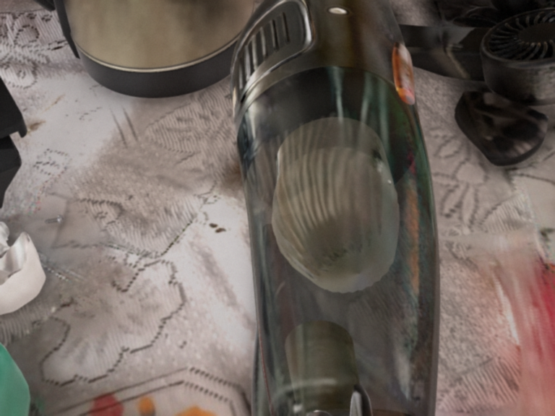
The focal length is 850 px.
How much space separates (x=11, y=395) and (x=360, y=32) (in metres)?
0.276

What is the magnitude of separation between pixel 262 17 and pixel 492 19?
218 mm

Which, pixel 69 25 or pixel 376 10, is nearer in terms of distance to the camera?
pixel 376 10

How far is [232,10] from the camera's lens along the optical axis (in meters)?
0.605

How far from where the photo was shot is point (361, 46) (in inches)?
19.06

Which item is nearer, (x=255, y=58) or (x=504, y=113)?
(x=255, y=58)

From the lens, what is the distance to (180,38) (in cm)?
59.0

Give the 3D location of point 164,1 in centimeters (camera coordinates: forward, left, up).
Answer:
(56.7, 7.5, 13.8)

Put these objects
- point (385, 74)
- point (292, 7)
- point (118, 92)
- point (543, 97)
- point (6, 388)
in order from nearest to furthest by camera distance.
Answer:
1. point (6, 388)
2. point (385, 74)
3. point (292, 7)
4. point (543, 97)
5. point (118, 92)

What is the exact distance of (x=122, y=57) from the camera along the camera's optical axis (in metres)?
0.601

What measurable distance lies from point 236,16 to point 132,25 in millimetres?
78

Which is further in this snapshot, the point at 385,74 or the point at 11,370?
the point at 385,74

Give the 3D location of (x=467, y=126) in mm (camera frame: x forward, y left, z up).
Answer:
(564, -126, 54)

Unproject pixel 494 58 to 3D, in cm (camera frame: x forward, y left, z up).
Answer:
(56.5, -14.4, 9.9)

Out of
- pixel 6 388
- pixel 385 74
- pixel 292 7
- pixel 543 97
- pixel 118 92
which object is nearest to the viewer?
pixel 6 388

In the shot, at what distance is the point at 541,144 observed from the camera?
56.1cm

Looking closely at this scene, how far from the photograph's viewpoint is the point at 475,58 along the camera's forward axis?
593mm

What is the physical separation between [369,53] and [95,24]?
0.211 m

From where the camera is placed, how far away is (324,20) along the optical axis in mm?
498

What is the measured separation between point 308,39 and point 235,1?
0.137m

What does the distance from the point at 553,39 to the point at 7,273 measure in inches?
14.84

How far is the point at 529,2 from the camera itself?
24.56 inches

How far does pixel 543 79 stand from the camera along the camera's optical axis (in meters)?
0.550
